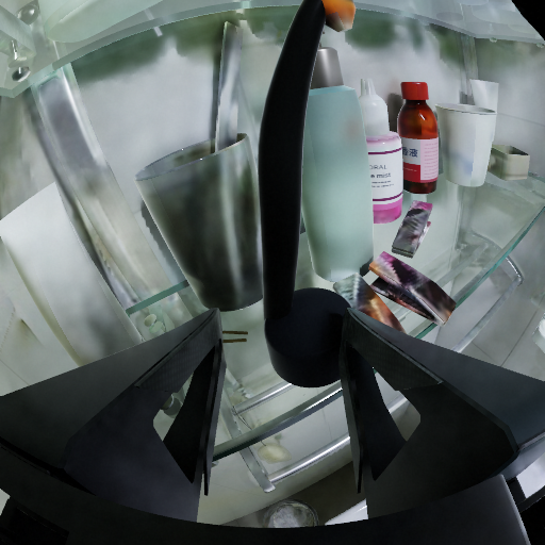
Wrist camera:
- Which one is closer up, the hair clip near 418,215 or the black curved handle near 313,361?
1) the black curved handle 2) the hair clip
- 1) the black curved handle
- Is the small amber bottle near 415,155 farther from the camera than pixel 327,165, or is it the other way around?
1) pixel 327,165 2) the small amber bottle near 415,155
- 2) the small amber bottle near 415,155
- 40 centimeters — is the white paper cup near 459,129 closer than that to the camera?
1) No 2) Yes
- 2) Yes
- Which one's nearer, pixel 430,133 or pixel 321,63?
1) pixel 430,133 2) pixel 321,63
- 2) pixel 321,63
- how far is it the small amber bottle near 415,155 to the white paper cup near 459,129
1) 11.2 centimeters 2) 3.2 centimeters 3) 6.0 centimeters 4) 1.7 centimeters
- 3) 6.0 centimeters
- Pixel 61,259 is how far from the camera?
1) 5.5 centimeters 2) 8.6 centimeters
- 2) 8.6 centimeters
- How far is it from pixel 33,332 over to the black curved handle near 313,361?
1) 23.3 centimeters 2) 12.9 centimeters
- 1) 23.3 centimeters
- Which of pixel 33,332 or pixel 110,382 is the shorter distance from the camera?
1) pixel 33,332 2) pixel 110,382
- 2) pixel 110,382
